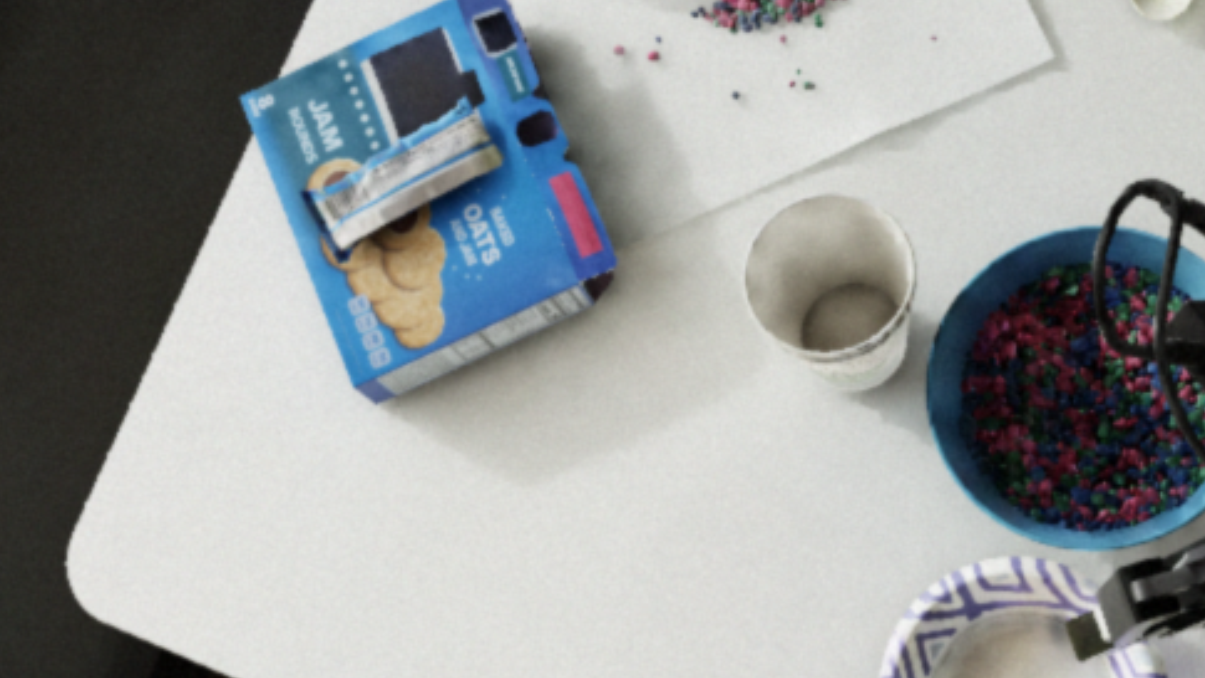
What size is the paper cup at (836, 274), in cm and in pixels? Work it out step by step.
Actual size ~ 8.9 cm
Endpoints: (742, 274), (916, 274)
Size in the image = 916 - 742 = 174 px
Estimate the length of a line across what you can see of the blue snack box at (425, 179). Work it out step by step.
Actual size ~ 20.2 cm
Endpoints: (367, 37), (496, 349)
Size in the image = sqrt((496 - 367)**2 + (349 - 37)**2) = 338 px
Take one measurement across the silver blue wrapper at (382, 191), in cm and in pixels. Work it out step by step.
Actual size ~ 11.2 cm
Endpoints: (318, 229), (486, 132)
Size in the image = sqrt((486 - 318)**2 + (229 - 132)**2) = 194 px
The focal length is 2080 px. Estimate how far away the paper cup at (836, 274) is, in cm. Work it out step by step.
Distance from the camera = focal length * actual size / size in the image = 2080 * 8.9 / 174 = 106.4 cm
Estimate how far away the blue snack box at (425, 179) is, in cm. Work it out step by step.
Distance from the camera = focal length * actual size / size in the image = 2080 * 20.2 / 338 = 124.3 cm
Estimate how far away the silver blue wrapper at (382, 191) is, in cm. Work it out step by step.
Distance from the camera = focal length * actual size / size in the image = 2080 * 11.2 / 194 = 120.1 cm
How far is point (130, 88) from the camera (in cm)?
158.6
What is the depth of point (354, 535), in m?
1.222
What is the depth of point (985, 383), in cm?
113.2
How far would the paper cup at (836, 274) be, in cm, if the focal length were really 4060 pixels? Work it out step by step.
Distance from the camera = focal length * actual size / size in the image = 4060 * 8.9 / 174 = 207.7 cm
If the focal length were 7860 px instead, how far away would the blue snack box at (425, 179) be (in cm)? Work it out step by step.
Distance from the camera = focal length * actual size / size in the image = 7860 * 20.2 / 338 = 469.7 cm
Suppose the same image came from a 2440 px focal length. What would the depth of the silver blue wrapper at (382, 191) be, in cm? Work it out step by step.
Distance from the camera = focal length * actual size / size in the image = 2440 * 11.2 / 194 = 140.9 cm
